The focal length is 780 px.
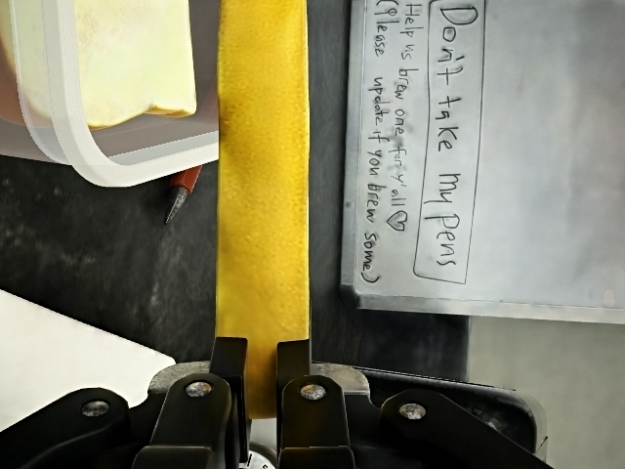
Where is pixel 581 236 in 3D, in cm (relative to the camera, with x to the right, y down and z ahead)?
(22.7, 0.2, 65.7)

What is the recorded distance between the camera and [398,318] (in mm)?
750

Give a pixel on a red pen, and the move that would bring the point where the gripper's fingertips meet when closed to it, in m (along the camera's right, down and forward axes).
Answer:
(177, 196), offset (-0.058, -0.043, 0.203)

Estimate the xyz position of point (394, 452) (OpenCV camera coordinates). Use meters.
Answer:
(0.015, 0.039, 0.139)

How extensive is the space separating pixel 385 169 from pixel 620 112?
199 millimetres

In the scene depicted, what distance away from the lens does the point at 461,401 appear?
0.377 metres

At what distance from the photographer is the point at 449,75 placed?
654 mm

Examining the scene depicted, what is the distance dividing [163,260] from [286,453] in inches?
11.41

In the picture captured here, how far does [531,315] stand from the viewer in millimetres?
666

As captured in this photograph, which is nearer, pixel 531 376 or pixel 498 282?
pixel 498 282

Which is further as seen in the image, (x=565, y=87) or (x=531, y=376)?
(x=531, y=376)

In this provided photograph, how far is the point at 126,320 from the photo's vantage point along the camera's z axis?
1.230ft

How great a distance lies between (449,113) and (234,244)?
51.3 cm

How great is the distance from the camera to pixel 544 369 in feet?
2.376

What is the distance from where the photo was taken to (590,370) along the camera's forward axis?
0.710 m

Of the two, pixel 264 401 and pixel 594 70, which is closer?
pixel 264 401

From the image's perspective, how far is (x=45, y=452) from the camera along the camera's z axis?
13.0 cm

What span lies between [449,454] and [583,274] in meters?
0.569
